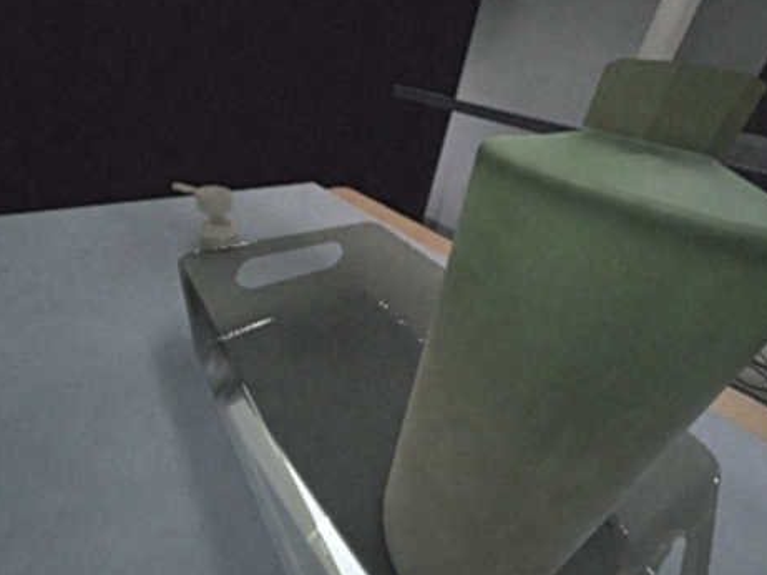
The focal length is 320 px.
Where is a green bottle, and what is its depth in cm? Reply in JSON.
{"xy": [591, 285], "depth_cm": 5.8}
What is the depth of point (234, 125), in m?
1.119
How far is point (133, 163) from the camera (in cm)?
99.7
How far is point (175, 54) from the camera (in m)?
0.936
